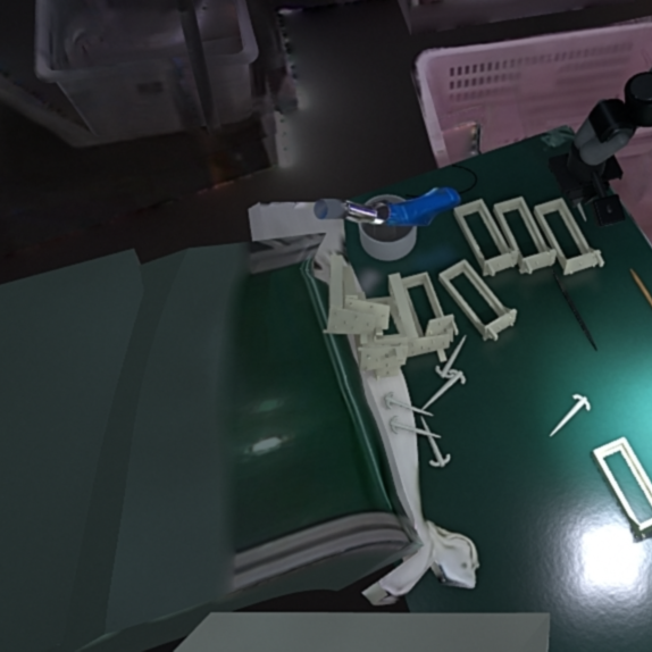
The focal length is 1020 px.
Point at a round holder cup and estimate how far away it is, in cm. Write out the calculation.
Location: (379, 250)
Edge pixels: (361, 240), (414, 244)
Apparent span = sqrt((414 - 361)^2 + (244 - 240)^2) = 53 px
Physical span ≈ 8.8 cm
Depth = focal length * physical span / apparent span = 1020 * 8.8 / 53 = 169.4 cm
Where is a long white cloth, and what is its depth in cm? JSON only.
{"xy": [449, 557], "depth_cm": 139.5}
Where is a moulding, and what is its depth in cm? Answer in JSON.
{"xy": [336, 319], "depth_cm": 149.2}
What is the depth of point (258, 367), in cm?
145.8
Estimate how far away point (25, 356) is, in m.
1.476
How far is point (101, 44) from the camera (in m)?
2.859
